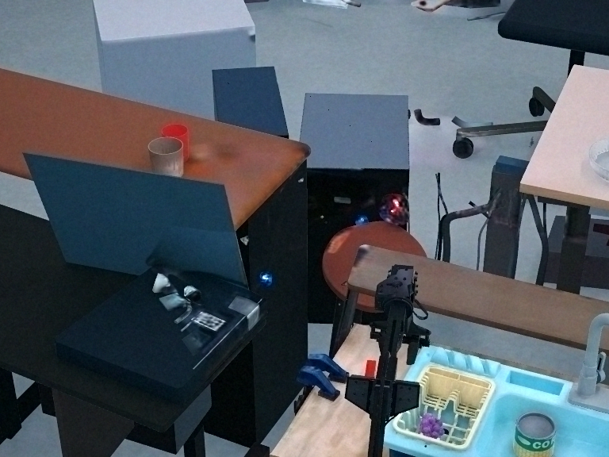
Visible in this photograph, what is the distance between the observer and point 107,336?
7.886 ft

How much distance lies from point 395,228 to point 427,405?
1109 mm

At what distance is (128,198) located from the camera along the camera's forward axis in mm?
2451

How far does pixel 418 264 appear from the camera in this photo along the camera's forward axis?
2.348m

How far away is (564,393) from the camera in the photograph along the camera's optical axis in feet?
6.763

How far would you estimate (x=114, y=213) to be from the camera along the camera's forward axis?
2.502m

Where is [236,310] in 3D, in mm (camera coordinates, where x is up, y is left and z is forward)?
(-163, 135, 2468)

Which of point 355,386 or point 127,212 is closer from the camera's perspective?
point 355,386

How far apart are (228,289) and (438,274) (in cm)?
45.6

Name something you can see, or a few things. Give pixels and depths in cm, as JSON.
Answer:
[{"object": "yellow dish rack", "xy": [447, 383], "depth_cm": 209.0}, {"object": "gray faucet", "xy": [591, 368], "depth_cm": 201.2}, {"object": "dark rectangular panel", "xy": [115, 231], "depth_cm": 254.6}, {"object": "can", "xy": [543, 450], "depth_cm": 199.3}]

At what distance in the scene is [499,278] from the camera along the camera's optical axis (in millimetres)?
2310

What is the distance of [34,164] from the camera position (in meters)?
2.456

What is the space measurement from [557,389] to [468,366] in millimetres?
154

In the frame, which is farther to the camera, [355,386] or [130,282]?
[130,282]

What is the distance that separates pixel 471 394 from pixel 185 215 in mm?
695

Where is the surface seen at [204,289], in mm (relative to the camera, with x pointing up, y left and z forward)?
(-125, 204, 2527)

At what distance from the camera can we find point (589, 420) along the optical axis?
2.021 metres

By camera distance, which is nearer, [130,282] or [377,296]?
[377,296]
